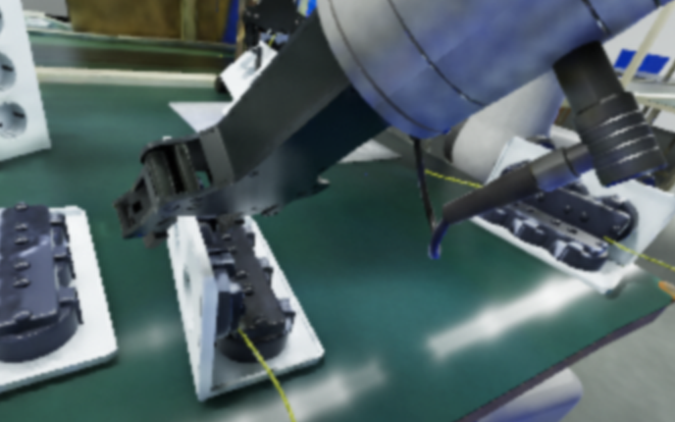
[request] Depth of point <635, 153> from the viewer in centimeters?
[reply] 8.5 centimetres
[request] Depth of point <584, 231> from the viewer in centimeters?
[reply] 46.3 centimetres
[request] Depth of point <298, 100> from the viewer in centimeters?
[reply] 11.4 centimetres
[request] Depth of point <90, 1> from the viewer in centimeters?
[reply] 98.2 centimetres
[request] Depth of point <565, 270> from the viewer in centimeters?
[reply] 42.8 centimetres
